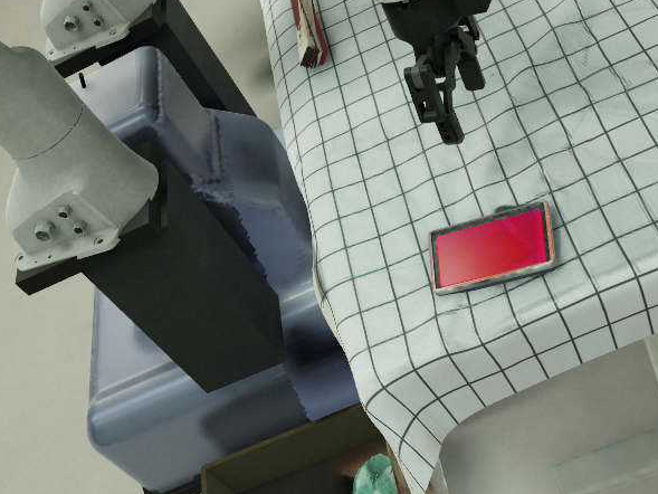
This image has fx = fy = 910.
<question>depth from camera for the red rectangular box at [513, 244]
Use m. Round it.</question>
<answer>~0.90m</answer>
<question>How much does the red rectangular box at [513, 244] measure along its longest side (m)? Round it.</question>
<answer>~0.13m</answer>
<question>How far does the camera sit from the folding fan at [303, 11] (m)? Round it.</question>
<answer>~1.29m</answer>
